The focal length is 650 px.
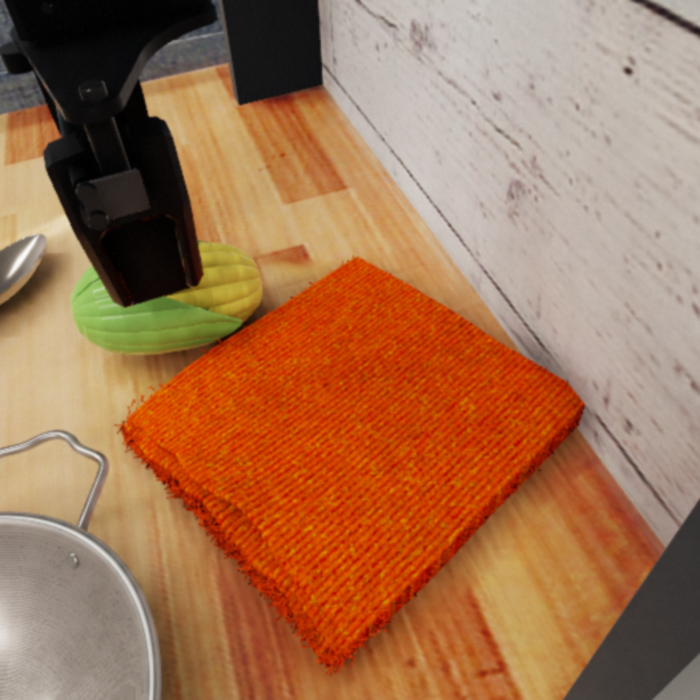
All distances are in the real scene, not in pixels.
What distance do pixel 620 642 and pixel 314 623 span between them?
0.254 ft

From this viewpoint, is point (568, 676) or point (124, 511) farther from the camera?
point (124, 511)

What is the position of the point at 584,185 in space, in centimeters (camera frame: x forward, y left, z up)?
(17.1, -6.1, 4.3)

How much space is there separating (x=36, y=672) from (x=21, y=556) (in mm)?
28

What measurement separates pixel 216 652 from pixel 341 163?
0.236m

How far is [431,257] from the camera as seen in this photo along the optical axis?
10.59 inches

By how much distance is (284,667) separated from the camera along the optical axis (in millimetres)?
160

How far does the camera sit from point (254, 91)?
1.213 ft

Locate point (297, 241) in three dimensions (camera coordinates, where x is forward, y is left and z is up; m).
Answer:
(0.280, 0.023, 0.047)

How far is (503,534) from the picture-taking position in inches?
7.21

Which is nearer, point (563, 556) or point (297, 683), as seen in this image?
point (297, 683)

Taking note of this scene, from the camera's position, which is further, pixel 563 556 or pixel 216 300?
pixel 216 300

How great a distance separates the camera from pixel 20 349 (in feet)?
0.790

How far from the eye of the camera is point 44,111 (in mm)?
379

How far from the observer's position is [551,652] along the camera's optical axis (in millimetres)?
161

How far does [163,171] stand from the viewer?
0.150 m

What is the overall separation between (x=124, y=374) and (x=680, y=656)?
0.190 metres

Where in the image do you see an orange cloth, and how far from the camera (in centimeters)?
(318, 473), 18.5 centimeters
